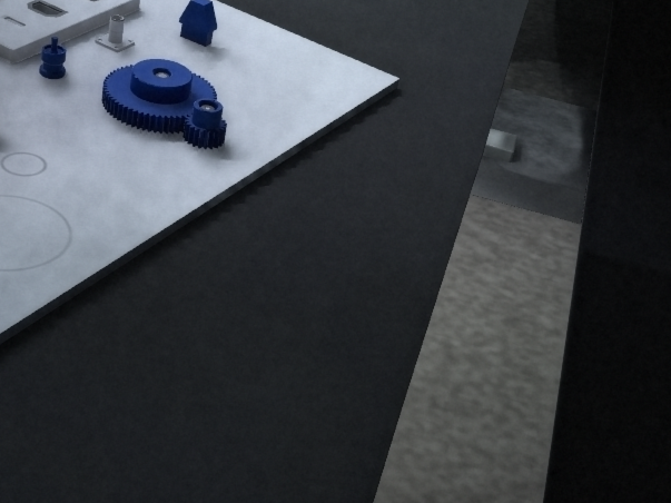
What's the range from the camera to pixel column 59, row 465?
(A) 75.2 centimeters
(B) 52.7 centimeters
(B)
What is the direct line distance between the large blue gear near column 147, row 96 and the small blue block near column 201, row 31?
(A) 10.3 centimeters
(B) 6.2 centimeters
(C) 17.1 centimeters
(A)
From the camera, how far is the small blue block near column 201, row 31?
(A) 82.8 centimeters
(B) 40.8 centimeters
(A)
Range to the small blue gear near column 203, row 129?
(A) 33.2 centimeters
(B) 72.6 centimeters
(B)
What's the depth to pixel column 348, row 211?
(A) 20.4 centimeters
(B) 71.7 centimeters
(C) 47.2 centimeters
(D) 31.1 centimeters
(B)
What's the range from the camera to pixel column 51, row 195?
(A) 66.7 centimeters
(B) 32.1 centimeters
(A)
Estimate, in the real 3D scene, the distance from pixel column 367, row 89 to pixel column 456, row 3.
(A) 37.9 centimeters
(B) 18.1 centimeters
(B)
From the camera's viewpoint, is pixel column 7, row 441 closer in than pixel column 367, row 89?
(A) No
(B) Yes
(B)
